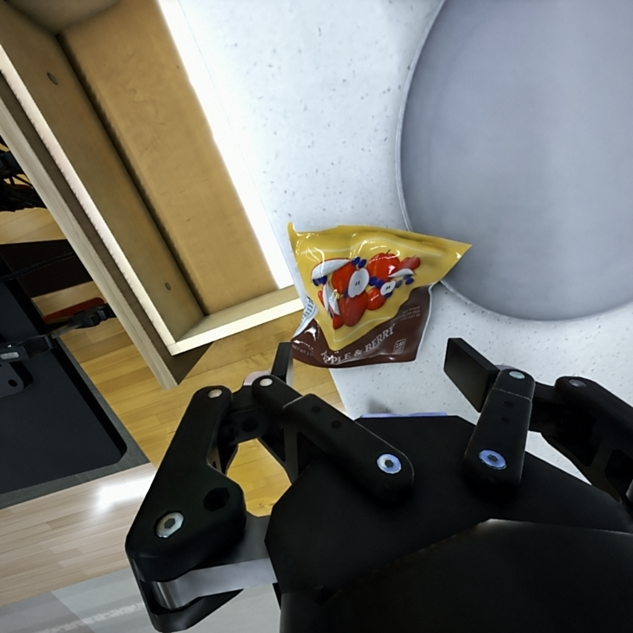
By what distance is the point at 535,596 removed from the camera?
0.030 meters

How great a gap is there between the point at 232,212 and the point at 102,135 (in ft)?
0.526

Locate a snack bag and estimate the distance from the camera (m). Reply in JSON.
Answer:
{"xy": [390, 289], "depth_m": 0.205}

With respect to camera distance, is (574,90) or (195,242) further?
(195,242)

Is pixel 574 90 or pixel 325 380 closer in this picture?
pixel 574 90

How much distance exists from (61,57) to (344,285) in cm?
40.1

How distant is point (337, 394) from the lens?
4.188 ft

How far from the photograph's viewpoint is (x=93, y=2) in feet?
0.939

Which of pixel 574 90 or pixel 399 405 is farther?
pixel 399 405

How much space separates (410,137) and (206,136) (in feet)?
0.836

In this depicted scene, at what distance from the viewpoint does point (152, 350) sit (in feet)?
1.014

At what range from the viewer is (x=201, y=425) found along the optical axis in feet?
0.289

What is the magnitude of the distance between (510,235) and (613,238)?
0.267 feet

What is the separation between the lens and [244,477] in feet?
4.707

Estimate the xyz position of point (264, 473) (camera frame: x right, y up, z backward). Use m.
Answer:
(-0.261, -0.784, -1.426)

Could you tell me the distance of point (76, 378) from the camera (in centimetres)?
36.6

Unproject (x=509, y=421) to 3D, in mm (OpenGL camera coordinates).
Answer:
(55, -30, -82)

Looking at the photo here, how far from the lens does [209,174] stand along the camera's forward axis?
34.9 centimetres
